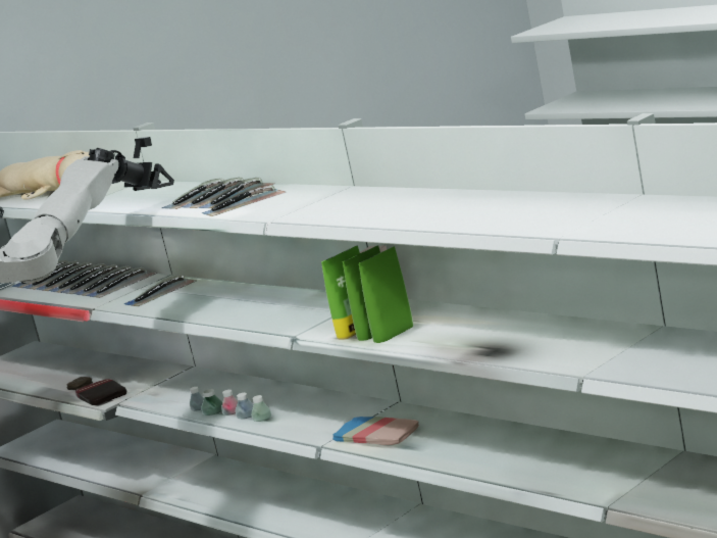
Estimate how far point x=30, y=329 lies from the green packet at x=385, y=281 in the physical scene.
~2.4 m

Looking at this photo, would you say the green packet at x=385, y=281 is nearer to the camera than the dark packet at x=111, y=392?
yes

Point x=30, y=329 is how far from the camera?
~5.6 m

